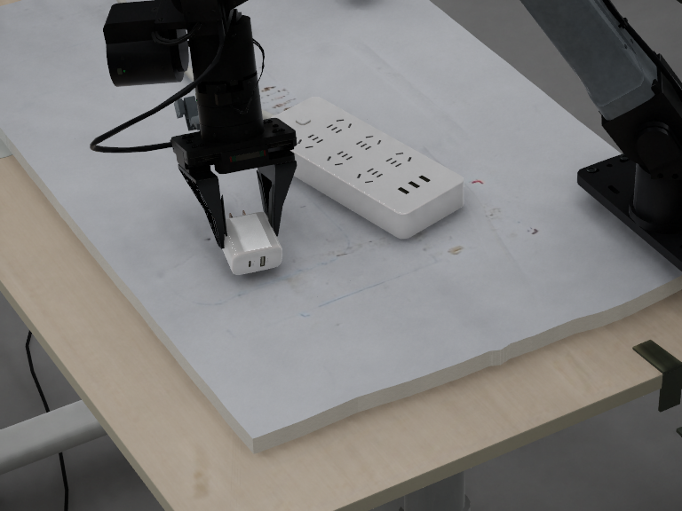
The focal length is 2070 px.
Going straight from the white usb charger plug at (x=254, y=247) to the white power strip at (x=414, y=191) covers 0.17 m.
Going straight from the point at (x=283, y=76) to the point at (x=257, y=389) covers 0.51 m.
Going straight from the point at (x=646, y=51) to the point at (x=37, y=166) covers 0.62 m.
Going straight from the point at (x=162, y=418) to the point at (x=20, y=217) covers 0.34 m.
